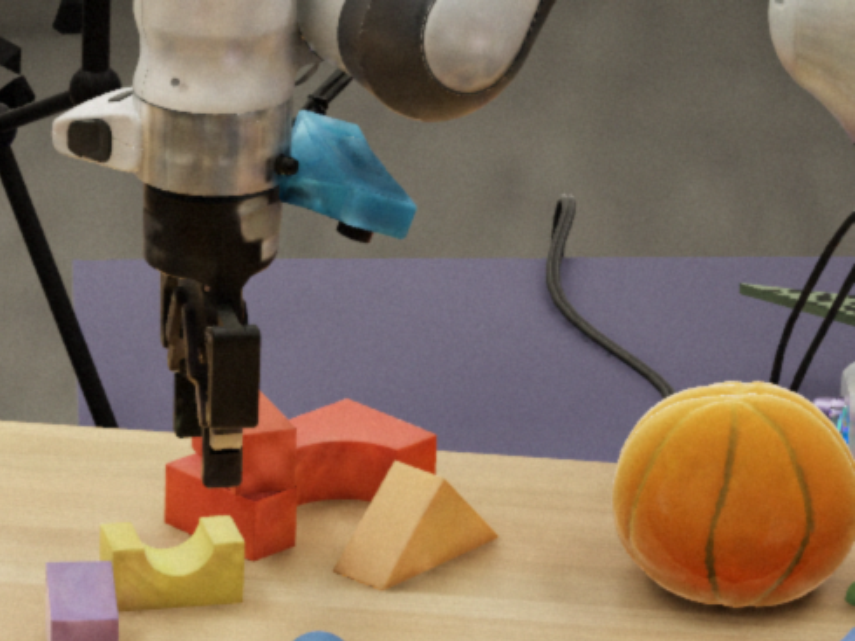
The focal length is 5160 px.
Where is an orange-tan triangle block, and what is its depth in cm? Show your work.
Pixel: (433, 521)
Edges: (397, 584), (452, 487)
Span in pixels = sqrt((452 - 397)**2 + (584 - 487)**2) = 112 px
Physical span ~ 6.5 cm
Depth = focal length * physical span / span in pixels = 5160 * 6.5 / 112 = 299.5 cm
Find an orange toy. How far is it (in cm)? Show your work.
Pixel: (691, 475)
Edges: (732, 380), (732, 607)
Span in pixels = 607 - 380 = 227 px
Physical span ~ 13.3 cm
Depth = focal length * physical span / span in pixels = 5160 * 13.3 / 227 = 302.3 cm
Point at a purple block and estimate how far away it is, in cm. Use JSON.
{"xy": [88, 592], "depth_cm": 280.4}
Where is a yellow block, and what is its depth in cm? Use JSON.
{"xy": [185, 577], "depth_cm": 287.3}
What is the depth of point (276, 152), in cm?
277.4
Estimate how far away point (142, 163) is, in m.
2.780
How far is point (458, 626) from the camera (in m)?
2.864
